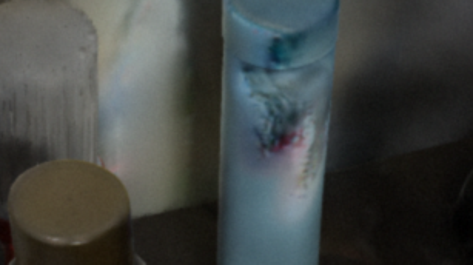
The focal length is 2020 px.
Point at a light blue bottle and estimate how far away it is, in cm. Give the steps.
Location: (264, 125)
Opposite edges: (220, 153), (326, 156)
Apparent size = sqrt((326 - 220)^2 + (156 - 153)^2) = 106 px
True size: about 4.1 cm
Depth = focal length * true size / apparent size = 2020 * 4.1 / 106 = 78.1 cm
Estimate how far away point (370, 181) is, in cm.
91.2
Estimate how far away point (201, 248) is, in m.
0.873
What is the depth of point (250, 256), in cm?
80.7
